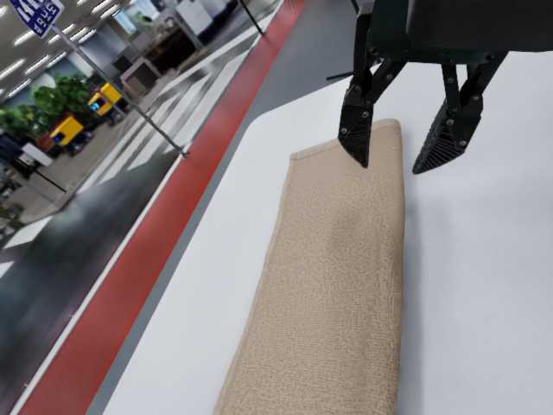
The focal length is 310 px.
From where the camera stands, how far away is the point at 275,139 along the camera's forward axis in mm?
593

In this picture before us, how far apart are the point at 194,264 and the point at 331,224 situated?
23.6 cm

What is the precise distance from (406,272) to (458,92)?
153 millimetres

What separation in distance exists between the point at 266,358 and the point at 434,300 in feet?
0.515

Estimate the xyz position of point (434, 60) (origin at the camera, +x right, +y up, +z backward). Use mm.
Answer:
(101, 94, -198)

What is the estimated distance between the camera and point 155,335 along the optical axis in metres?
0.424

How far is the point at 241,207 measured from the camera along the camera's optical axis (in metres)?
0.507

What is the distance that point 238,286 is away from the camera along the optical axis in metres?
0.393

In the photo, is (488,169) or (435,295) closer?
(435,295)

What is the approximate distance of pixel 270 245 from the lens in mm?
388

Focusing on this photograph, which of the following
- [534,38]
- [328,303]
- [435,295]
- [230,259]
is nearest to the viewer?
[534,38]

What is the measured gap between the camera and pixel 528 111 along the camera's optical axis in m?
0.316

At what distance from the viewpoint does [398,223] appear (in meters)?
0.296

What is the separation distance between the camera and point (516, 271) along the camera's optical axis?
0.233m

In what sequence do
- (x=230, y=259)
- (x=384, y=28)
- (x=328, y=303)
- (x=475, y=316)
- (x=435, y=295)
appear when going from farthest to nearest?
(x=230, y=259) → (x=328, y=303) → (x=435, y=295) → (x=475, y=316) → (x=384, y=28)

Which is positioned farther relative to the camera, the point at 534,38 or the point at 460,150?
the point at 460,150

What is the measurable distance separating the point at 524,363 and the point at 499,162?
0.181 meters

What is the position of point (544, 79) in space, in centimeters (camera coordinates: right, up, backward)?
(28.4, 13.6, -32.9)

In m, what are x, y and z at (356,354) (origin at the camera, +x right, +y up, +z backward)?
(0.064, -0.117, -0.248)

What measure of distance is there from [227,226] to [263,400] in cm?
27.3

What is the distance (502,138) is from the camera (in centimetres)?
31.2

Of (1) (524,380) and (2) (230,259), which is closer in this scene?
(1) (524,380)

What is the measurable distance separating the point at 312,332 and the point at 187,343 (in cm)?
17.8
